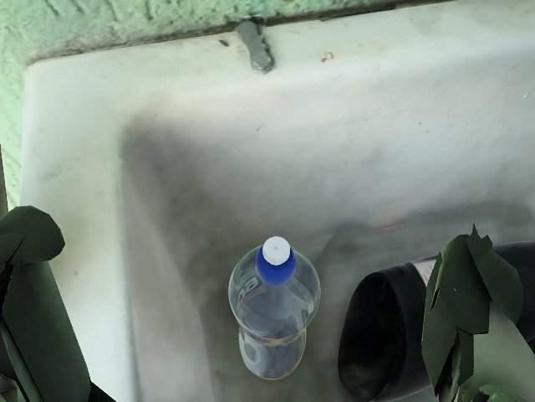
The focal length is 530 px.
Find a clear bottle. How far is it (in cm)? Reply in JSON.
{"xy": [277, 351], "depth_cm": 40.4}
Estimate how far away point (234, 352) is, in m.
0.498
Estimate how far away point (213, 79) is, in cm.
29.3
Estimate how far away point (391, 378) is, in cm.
41.4
